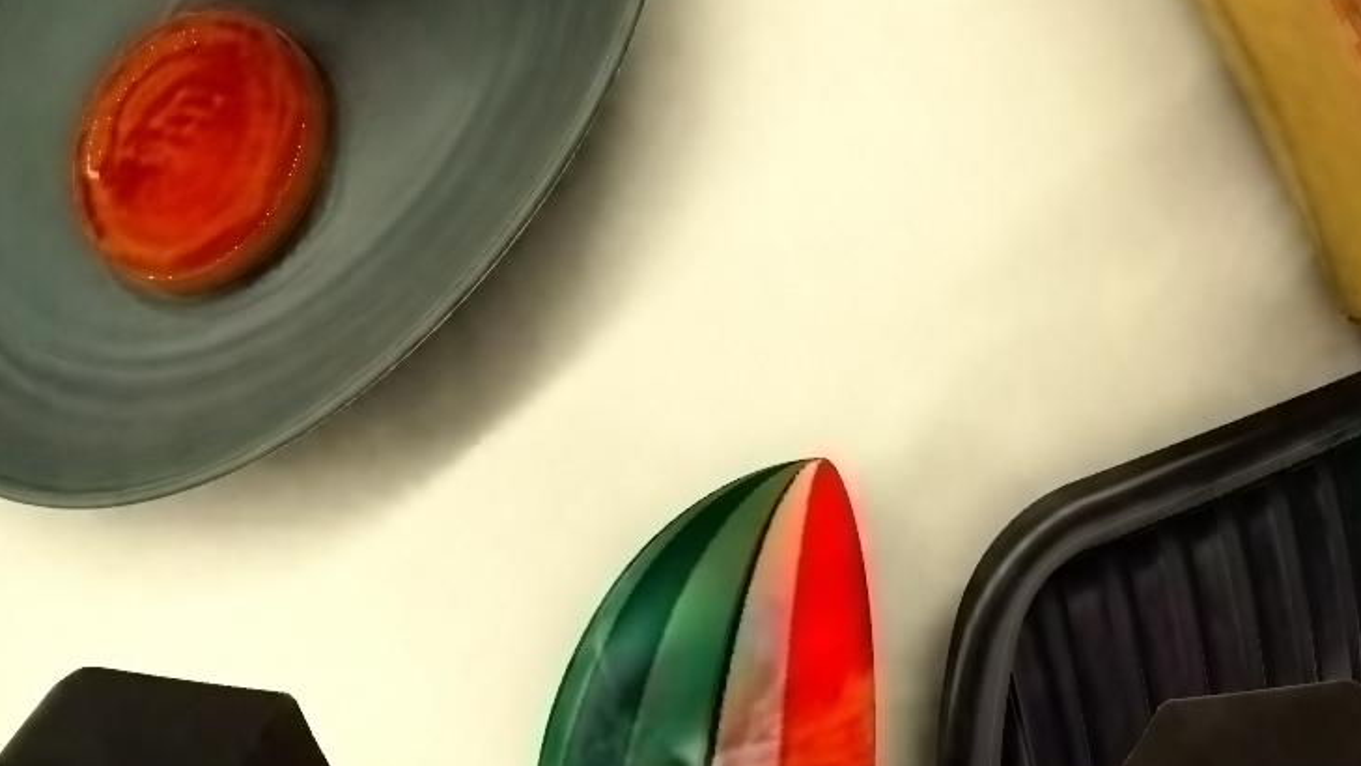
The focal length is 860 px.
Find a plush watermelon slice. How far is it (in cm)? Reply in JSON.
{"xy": [753, 666], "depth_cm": 12.2}
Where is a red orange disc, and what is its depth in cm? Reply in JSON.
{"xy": [154, 178], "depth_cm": 16.8}
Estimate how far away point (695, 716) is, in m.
0.115
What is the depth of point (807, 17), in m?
0.180
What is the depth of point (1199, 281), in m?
0.178
